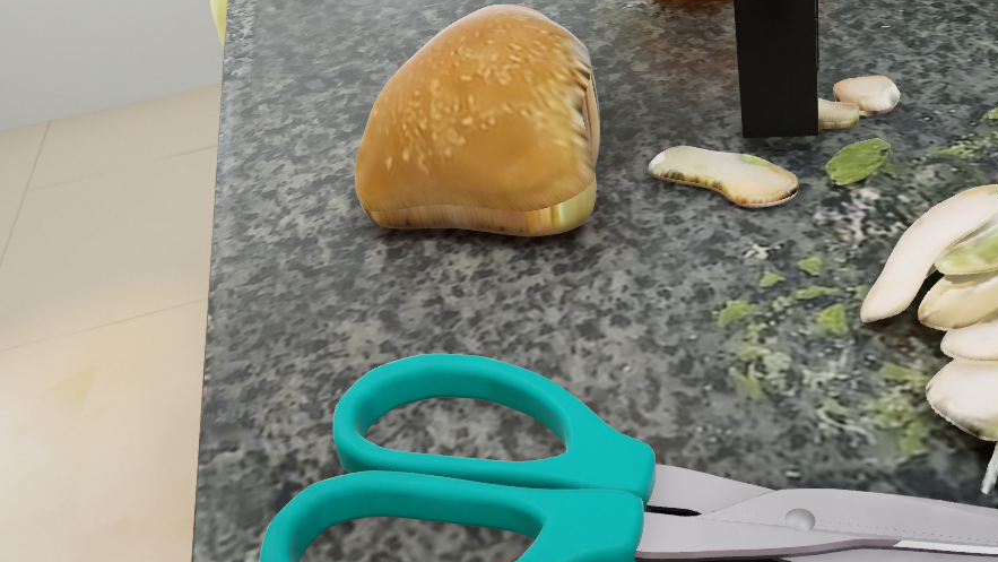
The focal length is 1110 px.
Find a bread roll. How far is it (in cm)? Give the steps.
Location: (488, 122)
Opposite edges: (370, 111), (600, 125)
Apparent size = √((600 - 370)² + (125 - 111)²) = 230 px
True size ≈ 8.5 cm
Distance from the camera = focal length × true size / apparent size = 1110 × 8.5 / 230 = 41.0 cm
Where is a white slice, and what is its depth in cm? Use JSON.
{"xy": [927, 238], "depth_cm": 34.1}
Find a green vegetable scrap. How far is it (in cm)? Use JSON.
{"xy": [848, 160], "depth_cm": 41.4}
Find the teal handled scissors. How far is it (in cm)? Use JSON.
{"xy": [914, 537], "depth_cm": 25.8}
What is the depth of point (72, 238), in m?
2.120
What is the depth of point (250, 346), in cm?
36.6
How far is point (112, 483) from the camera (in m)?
1.520
